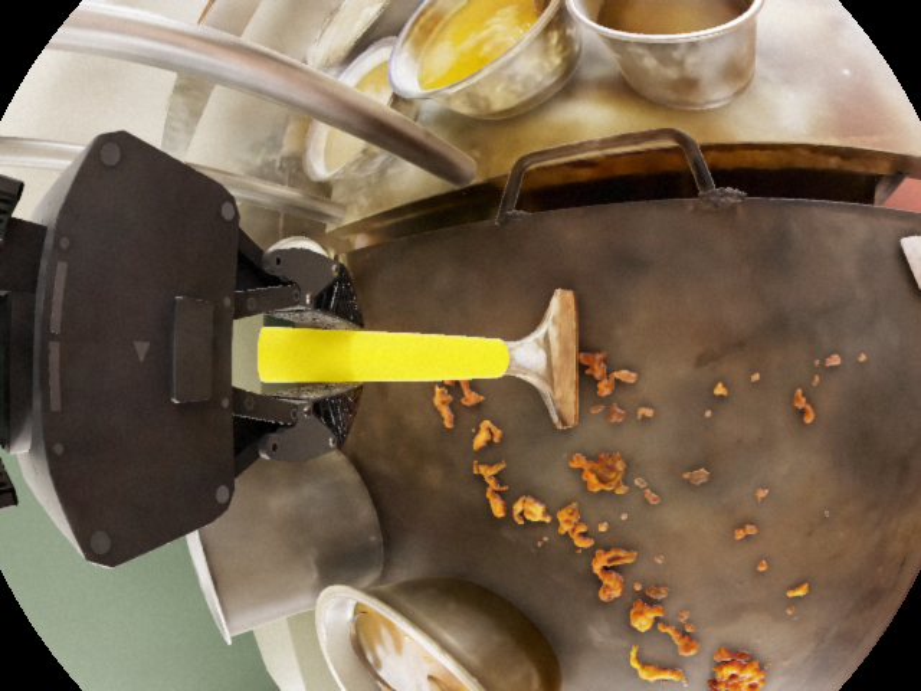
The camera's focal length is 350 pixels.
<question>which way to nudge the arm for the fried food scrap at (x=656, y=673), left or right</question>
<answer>Right.</answer>
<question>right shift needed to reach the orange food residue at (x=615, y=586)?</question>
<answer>Yep.</answer>
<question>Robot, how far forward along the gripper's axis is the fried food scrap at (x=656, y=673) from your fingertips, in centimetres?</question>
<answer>Around 1.1 cm.</answer>
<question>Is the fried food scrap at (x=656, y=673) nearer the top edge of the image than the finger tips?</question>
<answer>Nope.</answer>
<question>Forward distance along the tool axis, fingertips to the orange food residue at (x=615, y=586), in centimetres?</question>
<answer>Around 3.8 cm.</answer>
